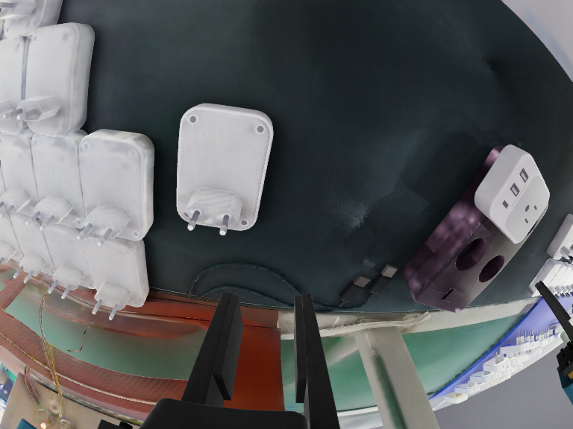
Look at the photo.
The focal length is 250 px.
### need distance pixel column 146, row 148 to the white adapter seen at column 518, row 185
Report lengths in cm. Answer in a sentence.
The estimated distance from the white adapter seen at column 518, row 185 to pixel column 146, row 148 is 26.7 centimeters.

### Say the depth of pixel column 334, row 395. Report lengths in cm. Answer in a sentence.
Pixel column 334, row 395 has a depth from the camera of 46.3 centimeters.

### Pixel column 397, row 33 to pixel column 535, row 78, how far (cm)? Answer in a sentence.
Going straight from pixel column 397, row 33 to pixel column 535, row 78 covers 17.6 centimeters.

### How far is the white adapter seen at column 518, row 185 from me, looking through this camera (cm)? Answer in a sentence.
The white adapter seen at column 518, row 185 is at a depth of 13.0 centimeters.

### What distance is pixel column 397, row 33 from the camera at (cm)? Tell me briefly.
Pixel column 397, row 33 sits 13.4 centimeters from the camera.

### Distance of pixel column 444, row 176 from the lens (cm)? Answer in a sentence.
Pixel column 444, row 176 lies at roughly 19.5 centimeters from the camera.

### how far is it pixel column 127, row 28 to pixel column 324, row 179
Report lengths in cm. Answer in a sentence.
In the real scene, pixel column 127, row 28 and pixel column 324, row 179 are separated by 18.7 centimeters, point to point.

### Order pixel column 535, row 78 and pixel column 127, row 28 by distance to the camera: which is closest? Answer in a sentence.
In the depth comparison of pixel column 535, row 78 and pixel column 127, row 28, the closer one is pixel column 127, row 28.

